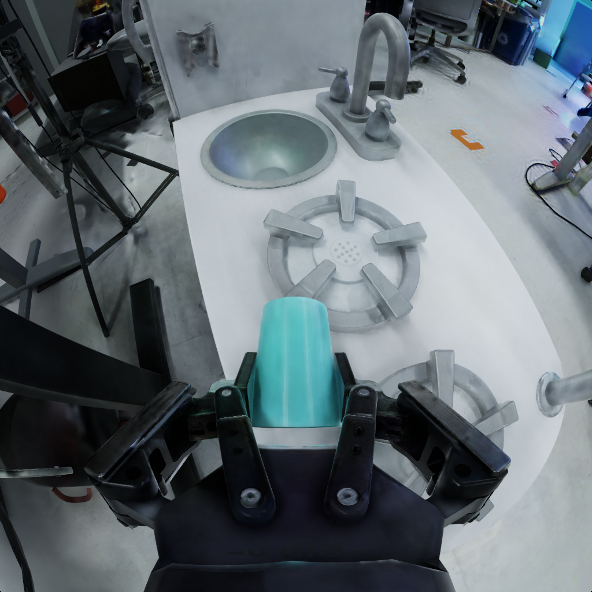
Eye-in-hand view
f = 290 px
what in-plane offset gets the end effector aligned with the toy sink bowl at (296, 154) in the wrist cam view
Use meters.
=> Right 0.001m / up 0.169m.
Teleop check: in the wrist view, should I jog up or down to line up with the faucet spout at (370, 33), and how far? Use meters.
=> Up 0.283m.
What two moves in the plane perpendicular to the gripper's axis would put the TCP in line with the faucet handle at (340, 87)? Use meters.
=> Right 0.060m / up 0.262m.
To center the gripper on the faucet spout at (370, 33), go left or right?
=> Right.
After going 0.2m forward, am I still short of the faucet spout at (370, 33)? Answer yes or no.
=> No.
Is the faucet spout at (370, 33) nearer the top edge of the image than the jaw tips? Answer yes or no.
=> Yes.
